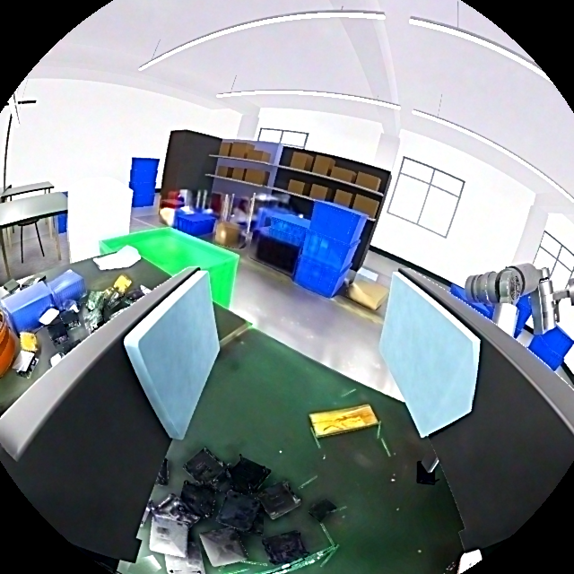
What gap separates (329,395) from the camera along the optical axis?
379 mm

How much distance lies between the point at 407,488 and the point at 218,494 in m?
0.270

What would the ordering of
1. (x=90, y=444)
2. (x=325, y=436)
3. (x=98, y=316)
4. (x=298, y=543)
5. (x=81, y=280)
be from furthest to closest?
(x=81, y=280), (x=98, y=316), (x=325, y=436), (x=298, y=543), (x=90, y=444)

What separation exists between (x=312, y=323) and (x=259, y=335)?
1.460 meters

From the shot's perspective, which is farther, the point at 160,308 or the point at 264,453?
the point at 264,453

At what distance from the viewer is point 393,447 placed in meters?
0.291

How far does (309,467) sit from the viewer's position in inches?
9.73

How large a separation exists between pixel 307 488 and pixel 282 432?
94 millimetres

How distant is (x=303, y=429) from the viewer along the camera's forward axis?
0.305 metres

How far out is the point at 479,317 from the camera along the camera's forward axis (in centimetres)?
3.5

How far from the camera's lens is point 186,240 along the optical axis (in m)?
1.160

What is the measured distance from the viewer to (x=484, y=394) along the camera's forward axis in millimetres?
26

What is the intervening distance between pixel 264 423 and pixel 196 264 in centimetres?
82.6

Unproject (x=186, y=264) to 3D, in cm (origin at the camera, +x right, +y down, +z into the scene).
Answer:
(-44.1, -10.1, 95.2)

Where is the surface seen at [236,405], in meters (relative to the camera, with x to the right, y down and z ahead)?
(-0.078, 0.182, 0.316)

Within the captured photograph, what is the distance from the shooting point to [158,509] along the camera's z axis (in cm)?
14.1

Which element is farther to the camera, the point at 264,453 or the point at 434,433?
the point at 264,453
